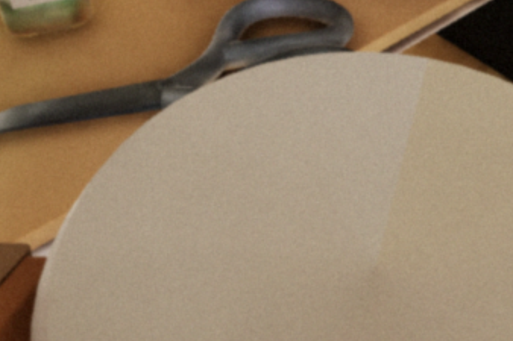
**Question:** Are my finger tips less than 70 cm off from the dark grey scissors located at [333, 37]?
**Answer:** Yes

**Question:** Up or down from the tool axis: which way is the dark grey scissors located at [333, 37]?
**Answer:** Down

